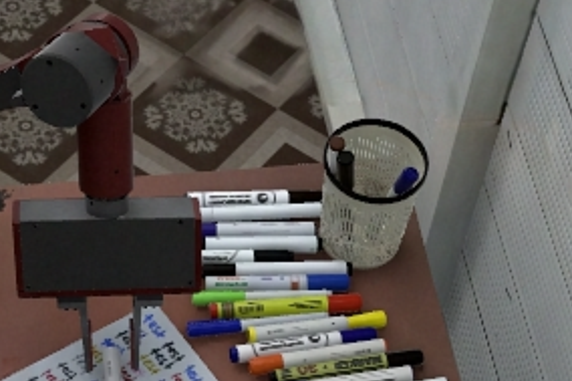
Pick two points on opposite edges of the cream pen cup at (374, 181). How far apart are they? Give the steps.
Physical size ≈ 14.5 cm
Edge pixels: (371, 267), (377, 119)
Size in the image = √((377 - 371)² + (267 - 119)²) = 148 px
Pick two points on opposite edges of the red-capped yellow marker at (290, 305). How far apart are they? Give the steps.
Physical size ≈ 14.7 cm
Edge pixels: (209, 311), (362, 301)
Size in the image = √((362 - 209)² + (311 - 301)²) = 153 px
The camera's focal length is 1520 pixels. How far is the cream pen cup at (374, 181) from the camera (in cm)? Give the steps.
Distance = focal length · physical size / size in the image = 1520 · 14.5 / 148 = 148.9 cm
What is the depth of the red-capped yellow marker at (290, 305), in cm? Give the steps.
Distance = focal length · physical size / size in the image = 1520 · 14.7 / 153 = 146.0 cm
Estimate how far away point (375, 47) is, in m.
2.480
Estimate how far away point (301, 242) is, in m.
1.493
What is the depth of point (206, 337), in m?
1.443
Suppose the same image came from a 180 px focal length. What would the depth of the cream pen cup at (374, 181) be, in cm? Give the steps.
Distance = focal length · physical size / size in the image = 180 · 14.5 / 148 = 17.6 cm
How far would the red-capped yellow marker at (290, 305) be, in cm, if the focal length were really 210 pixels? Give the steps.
Distance = focal length · physical size / size in the image = 210 · 14.7 / 153 = 20.2 cm
